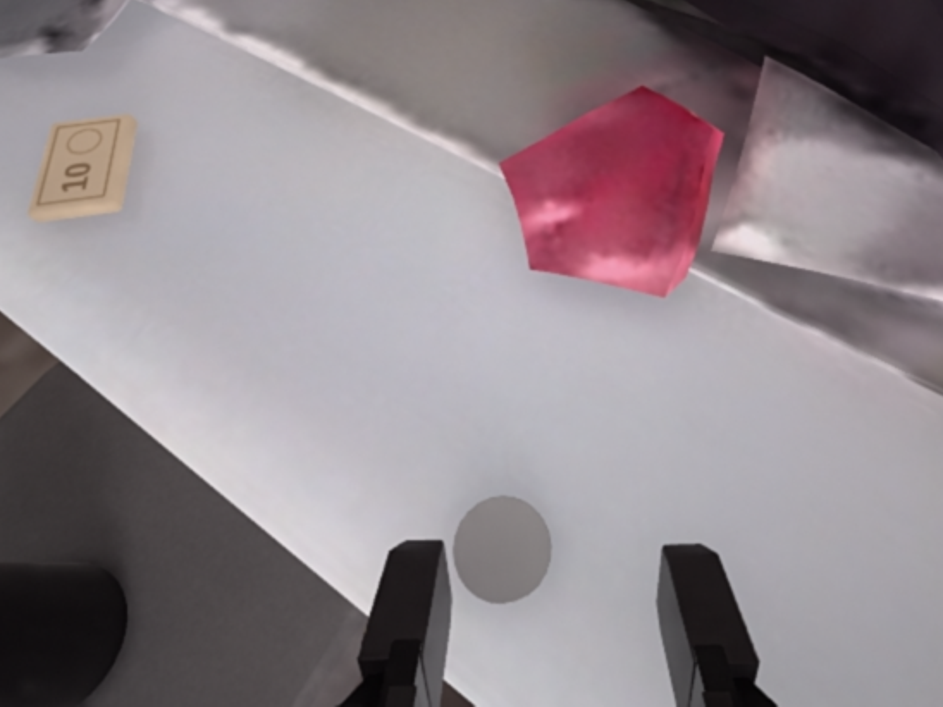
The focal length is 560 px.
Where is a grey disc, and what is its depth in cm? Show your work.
Position in the image: (501, 568)
Endpoints: (453, 549), (550, 549)
Apparent span = 550 - 453 = 97 px
Physical span ≈ 2.3 cm
Depth = focal length × physical span / apparent span = 560 × 2.3 / 97 = 13.3 cm
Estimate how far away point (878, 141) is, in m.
0.171
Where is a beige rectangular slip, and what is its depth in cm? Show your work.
Position in the image: (92, 159)
Endpoints: (41, 160), (127, 175)
Apparent span = √((127 - 41)² + (175 - 160)²) = 87 px
Physical span ≈ 2.8 cm
Depth = focal length × physical span / apparent span = 560 × 2.8 / 87 = 18.0 cm
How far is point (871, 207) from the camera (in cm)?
15.7
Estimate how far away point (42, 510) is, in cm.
57.6
